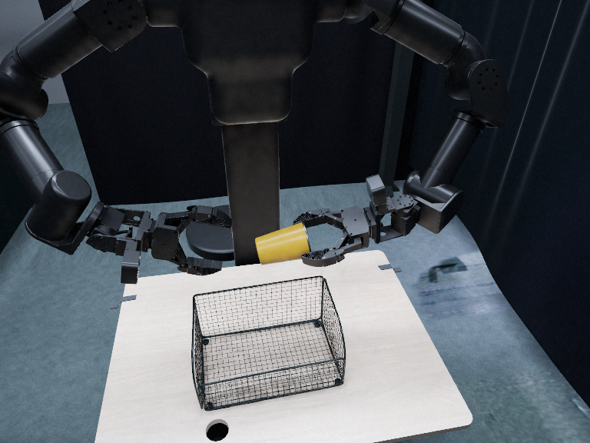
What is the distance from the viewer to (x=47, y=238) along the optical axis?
0.80 meters

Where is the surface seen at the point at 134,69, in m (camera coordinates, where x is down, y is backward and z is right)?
(-0.794, -2.261, -0.843)

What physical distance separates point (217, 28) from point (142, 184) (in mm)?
2037

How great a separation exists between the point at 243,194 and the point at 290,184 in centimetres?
167.3

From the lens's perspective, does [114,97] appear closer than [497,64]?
No

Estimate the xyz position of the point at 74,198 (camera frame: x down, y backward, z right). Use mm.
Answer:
(-40, -770, -394)

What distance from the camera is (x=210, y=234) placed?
1.78 meters

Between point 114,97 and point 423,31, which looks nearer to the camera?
point 423,31

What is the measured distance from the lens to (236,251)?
4.434ft

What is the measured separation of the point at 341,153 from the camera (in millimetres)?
2812

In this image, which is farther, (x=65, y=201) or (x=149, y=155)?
(x=149, y=155)

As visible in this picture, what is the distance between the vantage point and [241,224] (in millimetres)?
1292

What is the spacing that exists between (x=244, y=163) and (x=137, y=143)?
1557 millimetres

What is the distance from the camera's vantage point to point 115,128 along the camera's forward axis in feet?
8.05

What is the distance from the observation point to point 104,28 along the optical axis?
2.484 feet

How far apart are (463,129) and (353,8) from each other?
34.3 centimetres

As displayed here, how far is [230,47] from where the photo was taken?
82.0cm
